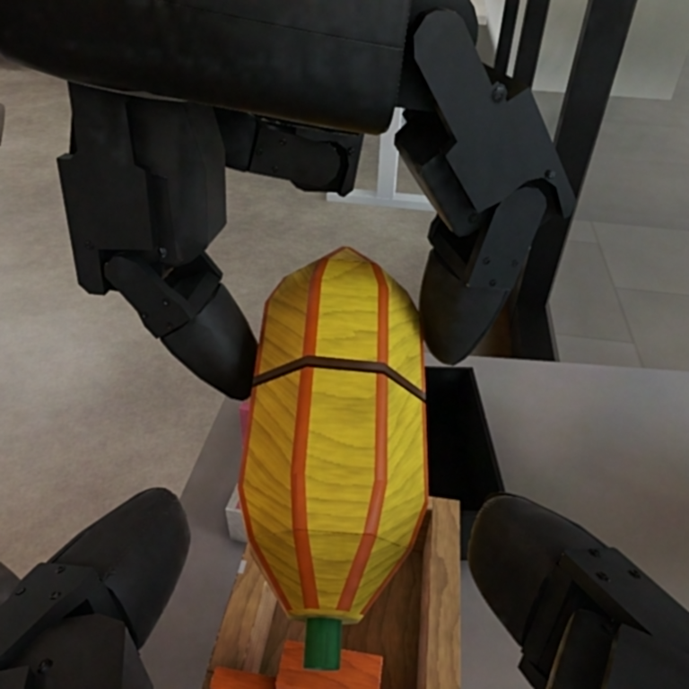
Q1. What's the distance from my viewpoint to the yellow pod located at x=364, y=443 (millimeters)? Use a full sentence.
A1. The estimated depth of the yellow pod located at x=364, y=443 from the camera is 132 mm.

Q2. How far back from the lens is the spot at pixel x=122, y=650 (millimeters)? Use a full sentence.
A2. The spot at pixel x=122, y=650 sits 92 mm from the camera.

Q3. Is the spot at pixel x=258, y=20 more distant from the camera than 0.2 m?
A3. No

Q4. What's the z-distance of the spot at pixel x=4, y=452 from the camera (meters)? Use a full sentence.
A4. Along the camera's viewing axis, the spot at pixel x=4, y=452 is 1.371 m out.

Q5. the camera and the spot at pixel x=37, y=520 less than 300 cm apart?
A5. Yes

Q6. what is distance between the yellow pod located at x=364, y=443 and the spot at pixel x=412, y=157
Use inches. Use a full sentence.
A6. Taking depth into account, the yellow pod located at x=364, y=443 and the spot at pixel x=412, y=157 are 2.6 in apart.

